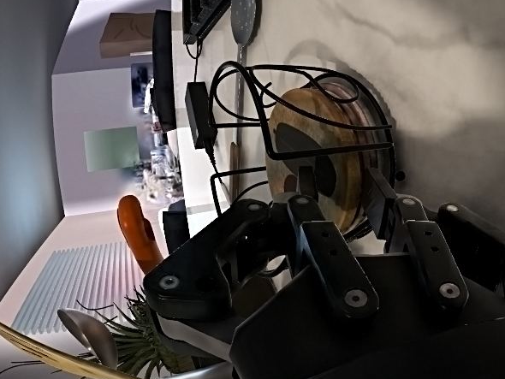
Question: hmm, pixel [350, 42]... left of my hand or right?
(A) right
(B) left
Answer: (A)

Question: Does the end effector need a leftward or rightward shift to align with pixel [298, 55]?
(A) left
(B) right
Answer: (A)

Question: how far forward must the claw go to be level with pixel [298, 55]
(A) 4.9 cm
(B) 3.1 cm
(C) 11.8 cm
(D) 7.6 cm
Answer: (C)

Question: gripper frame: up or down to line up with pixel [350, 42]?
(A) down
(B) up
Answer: (B)

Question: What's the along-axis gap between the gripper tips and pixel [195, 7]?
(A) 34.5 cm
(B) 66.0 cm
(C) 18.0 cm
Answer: (A)

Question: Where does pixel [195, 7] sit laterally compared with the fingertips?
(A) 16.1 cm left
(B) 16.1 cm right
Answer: (A)

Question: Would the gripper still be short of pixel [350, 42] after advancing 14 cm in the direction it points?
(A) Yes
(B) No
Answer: (B)

